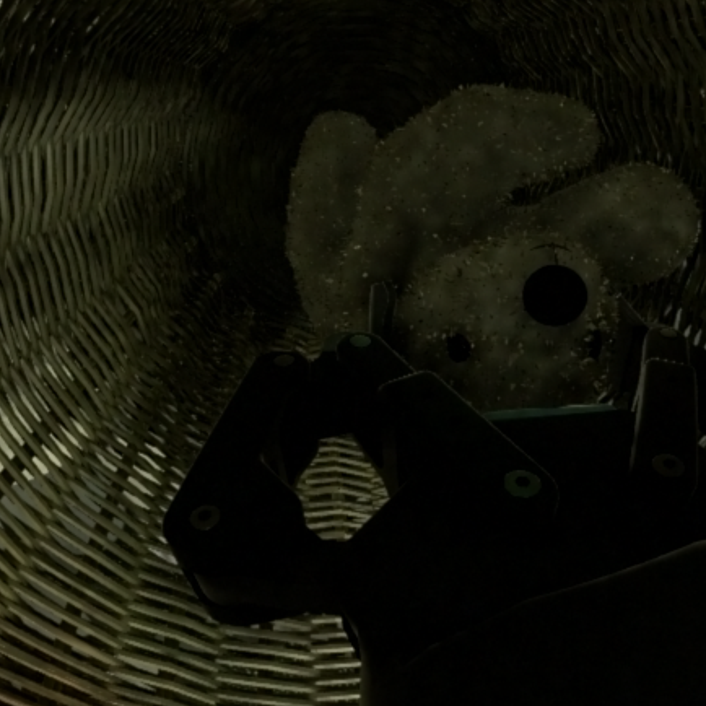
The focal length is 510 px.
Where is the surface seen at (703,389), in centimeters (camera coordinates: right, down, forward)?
(9.0, 1.2, 10.9)

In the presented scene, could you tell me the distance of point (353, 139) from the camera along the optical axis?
0.194 meters

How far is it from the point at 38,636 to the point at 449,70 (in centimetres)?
27.2

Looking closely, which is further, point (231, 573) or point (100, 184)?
point (100, 184)

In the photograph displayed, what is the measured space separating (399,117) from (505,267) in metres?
0.149

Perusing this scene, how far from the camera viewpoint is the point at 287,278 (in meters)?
0.265

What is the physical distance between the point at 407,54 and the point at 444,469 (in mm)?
201

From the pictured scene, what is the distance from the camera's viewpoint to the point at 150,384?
19.3 cm

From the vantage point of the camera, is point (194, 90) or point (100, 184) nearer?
point (100, 184)

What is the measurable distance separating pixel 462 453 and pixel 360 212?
97 mm

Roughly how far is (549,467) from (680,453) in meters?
0.024

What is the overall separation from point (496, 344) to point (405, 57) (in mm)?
166

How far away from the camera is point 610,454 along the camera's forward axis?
0.273 feet

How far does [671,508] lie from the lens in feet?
0.218

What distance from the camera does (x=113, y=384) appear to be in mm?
173

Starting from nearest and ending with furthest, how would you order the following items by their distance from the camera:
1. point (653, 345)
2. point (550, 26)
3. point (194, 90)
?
point (653, 345), point (550, 26), point (194, 90)

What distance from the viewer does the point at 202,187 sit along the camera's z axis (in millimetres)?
239

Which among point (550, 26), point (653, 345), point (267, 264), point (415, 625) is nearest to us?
point (415, 625)

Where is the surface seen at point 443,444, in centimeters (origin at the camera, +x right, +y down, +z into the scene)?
(1.5, 1.5, 8.2)

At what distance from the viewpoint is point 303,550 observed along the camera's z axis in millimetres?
80

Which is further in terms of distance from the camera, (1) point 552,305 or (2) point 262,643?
(2) point 262,643

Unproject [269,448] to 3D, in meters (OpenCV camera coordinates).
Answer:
(-0.016, 0.019, 0.097)

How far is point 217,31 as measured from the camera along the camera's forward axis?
0.178 metres
